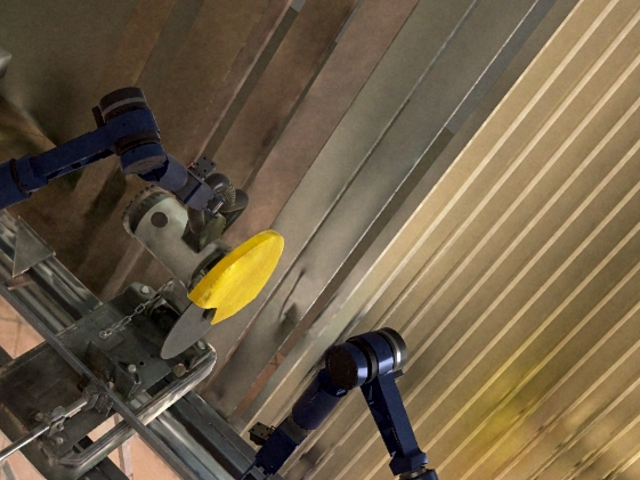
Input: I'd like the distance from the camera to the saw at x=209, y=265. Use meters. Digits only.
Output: 1.60
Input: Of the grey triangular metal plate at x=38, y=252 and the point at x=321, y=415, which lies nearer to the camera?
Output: point at x=321, y=415
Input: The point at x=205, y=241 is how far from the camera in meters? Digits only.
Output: 1.60
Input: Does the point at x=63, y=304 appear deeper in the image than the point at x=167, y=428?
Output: No
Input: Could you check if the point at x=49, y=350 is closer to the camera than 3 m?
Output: Yes
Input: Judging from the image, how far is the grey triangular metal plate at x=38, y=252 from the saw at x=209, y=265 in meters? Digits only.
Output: 0.51
